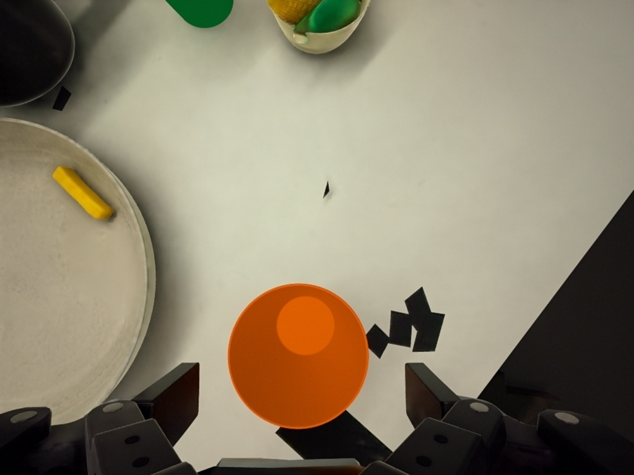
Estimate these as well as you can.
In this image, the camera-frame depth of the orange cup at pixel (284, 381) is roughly 20.3 cm.
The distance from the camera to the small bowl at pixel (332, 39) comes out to 23.4 cm.
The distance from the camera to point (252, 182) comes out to 25.5 cm.
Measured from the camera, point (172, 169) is 25.7 cm away.
